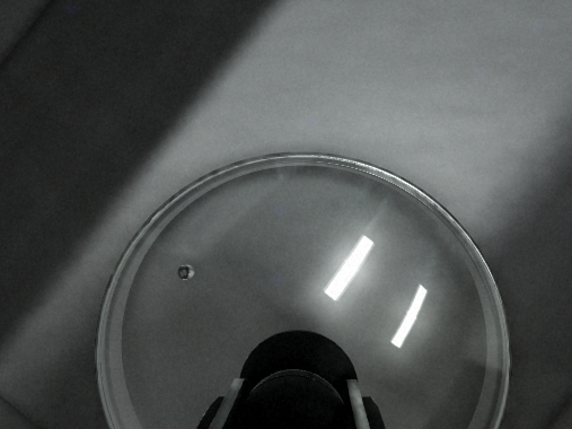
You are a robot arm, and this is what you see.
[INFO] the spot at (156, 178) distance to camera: 16.3 centimeters
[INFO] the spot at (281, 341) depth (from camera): 10.6 centimeters
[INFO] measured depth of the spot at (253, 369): 10.7 centimeters
